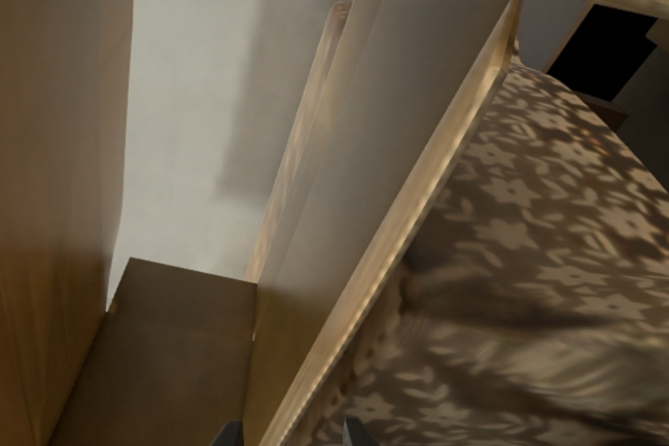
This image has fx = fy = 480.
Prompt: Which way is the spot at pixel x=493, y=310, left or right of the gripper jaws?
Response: Right, that's it.

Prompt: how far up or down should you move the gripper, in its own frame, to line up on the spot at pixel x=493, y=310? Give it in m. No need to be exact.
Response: The gripper should go 0.05 m down.

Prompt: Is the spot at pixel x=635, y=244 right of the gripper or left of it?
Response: Pretty sure it's right.

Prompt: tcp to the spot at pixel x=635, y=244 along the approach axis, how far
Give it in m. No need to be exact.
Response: It's 0.20 m.

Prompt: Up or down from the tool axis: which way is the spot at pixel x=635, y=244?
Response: The gripper should go down.

